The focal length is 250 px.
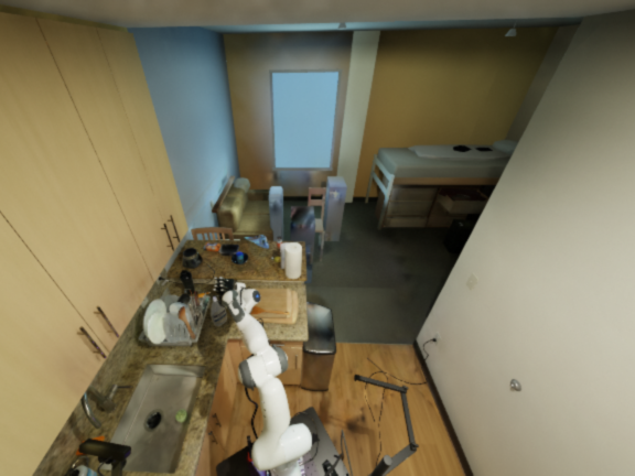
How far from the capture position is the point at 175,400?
4.741 ft

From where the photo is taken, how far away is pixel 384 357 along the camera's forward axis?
261.8 cm

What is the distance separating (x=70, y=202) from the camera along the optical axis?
2.391 feet

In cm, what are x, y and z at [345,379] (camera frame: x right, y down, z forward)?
(19.4, 132.5, 238.6)

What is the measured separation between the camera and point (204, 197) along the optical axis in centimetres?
281.9

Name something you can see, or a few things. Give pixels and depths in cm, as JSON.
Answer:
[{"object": "faucet", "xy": [108, 403], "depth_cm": 118.2}, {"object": "smaller wooden cutting board", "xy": [277, 295], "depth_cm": 197.6}, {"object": "dish rack", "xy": [189, 343], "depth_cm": 153.7}, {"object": "paper towel roll", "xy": [293, 259], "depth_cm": 191.0}]

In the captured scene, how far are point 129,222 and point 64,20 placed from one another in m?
0.744

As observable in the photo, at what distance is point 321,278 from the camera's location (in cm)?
343.3

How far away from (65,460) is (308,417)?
47.74 inches

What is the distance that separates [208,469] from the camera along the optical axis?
4.576ft

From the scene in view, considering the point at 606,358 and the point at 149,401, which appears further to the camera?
the point at 149,401

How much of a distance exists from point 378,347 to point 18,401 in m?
2.638

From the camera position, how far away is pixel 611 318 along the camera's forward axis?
1.177 m

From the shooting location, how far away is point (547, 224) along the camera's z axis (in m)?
1.429

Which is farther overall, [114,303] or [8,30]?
[114,303]

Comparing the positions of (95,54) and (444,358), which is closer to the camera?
(95,54)

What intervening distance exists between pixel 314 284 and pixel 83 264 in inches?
106.12

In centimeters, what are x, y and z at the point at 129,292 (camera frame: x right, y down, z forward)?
(-91.2, 26.0, 104.5)
